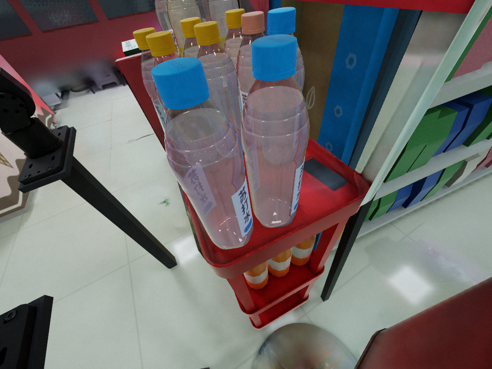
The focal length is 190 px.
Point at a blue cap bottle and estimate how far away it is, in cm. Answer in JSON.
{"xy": [275, 193], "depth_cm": 19.7}
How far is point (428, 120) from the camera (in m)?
0.477
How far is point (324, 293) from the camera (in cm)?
72.7
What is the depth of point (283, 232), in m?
0.254
